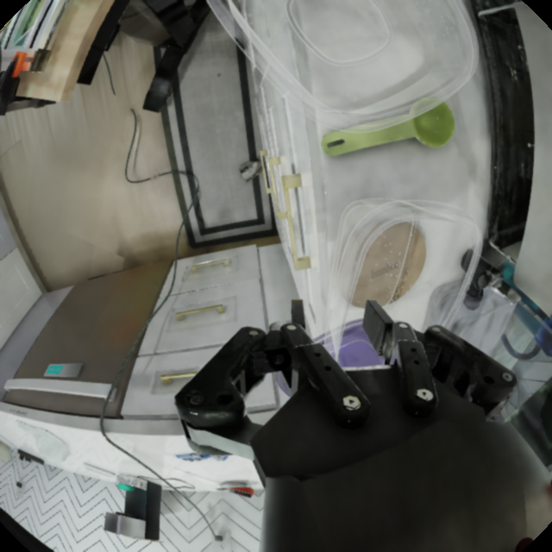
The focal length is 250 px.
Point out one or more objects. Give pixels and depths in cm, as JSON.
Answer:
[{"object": "drawer", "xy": [230, 272], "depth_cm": 92.3}, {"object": "black grey angular stand", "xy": [132, 523], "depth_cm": 46.5}]

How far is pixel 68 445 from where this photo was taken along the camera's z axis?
48.2cm

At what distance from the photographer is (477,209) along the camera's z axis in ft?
0.702

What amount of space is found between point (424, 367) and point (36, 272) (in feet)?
6.163

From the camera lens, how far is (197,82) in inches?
30.62

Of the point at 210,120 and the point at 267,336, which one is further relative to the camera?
the point at 210,120

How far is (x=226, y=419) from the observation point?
7.0 centimetres

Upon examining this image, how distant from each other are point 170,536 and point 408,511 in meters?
1.253

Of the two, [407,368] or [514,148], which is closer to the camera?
[407,368]

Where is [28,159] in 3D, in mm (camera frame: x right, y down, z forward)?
(-1275, -603, 766)

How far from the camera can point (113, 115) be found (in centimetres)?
78.7

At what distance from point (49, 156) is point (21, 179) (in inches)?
10.70

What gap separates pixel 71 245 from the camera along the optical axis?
1.068 metres

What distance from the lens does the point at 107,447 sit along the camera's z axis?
1.500 ft

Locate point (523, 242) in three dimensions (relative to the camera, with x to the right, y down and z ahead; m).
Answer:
(0.237, -0.032, 0.160)

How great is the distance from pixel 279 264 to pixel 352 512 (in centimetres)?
92.8

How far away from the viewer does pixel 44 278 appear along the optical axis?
1136 mm

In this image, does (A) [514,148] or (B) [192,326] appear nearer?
(A) [514,148]
